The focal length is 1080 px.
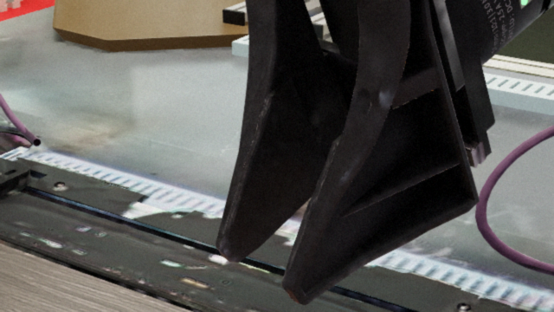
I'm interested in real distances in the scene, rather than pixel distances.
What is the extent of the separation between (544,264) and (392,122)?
0.310 m

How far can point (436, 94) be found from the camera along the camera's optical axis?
1.259 ft

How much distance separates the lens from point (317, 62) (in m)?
0.433

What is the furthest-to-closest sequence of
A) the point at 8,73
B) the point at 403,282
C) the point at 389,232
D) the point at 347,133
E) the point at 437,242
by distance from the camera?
the point at 8,73 → the point at 437,242 → the point at 403,282 → the point at 389,232 → the point at 347,133

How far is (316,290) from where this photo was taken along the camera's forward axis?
39.9 cm

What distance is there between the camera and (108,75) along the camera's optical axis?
3.718 feet

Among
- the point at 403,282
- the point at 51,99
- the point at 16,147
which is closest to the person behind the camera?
the point at 403,282

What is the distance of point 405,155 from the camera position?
0.408 m

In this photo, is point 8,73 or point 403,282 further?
point 8,73

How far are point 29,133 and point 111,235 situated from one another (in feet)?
0.637

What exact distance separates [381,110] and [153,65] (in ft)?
2.668

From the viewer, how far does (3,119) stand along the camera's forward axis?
101.4 cm

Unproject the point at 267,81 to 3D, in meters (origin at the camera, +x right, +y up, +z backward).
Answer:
(-0.004, 0.029, -0.419)

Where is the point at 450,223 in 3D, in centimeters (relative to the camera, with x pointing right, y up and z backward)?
(12.8, -5.0, -79.9)

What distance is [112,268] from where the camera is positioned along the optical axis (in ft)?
2.439

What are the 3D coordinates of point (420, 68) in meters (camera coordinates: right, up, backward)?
(0.050, 0.031, -0.376)

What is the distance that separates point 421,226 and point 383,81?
0.214 feet

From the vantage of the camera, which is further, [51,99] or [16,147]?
[51,99]

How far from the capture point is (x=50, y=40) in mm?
1260

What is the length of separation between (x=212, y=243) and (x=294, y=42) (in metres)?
0.367

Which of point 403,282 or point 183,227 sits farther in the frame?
point 183,227

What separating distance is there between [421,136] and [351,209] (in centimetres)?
4.0

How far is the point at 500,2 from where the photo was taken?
412mm
